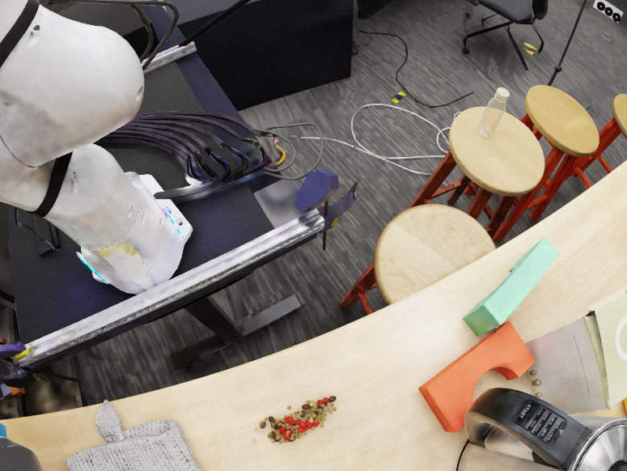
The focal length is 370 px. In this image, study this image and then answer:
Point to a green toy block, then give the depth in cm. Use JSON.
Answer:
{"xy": [498, 307], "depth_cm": 42.8}

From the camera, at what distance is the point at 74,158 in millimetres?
338

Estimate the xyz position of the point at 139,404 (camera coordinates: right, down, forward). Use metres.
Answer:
(-0.230, 0.242, 0.439)

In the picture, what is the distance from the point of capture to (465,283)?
522 millimetres

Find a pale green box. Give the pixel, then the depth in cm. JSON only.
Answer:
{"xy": [622, 336], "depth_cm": 31.3}

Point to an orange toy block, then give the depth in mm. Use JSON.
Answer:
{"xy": [447, 384], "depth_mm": 426}

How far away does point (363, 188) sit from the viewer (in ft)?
5.66

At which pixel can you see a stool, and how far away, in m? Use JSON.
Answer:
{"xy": [554, 118], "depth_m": 1.092}

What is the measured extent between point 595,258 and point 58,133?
30.64 inches

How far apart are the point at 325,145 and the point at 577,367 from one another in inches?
64.01

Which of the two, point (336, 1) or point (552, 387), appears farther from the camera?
point (336, 1)

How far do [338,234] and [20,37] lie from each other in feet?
4.90

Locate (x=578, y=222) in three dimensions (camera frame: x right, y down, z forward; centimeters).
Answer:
(48.8, -0.9, 56.3)

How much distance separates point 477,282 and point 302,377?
288 millimetres

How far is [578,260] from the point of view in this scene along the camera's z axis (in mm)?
532

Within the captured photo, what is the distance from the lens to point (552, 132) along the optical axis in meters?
1.06

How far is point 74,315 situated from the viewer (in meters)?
0.52

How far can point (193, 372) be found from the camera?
4.486 ft

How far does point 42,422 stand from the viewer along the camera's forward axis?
40.8 centimetres

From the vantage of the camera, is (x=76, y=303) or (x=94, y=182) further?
(x=76, y=303)

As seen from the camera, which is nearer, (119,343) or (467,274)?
(467,274)
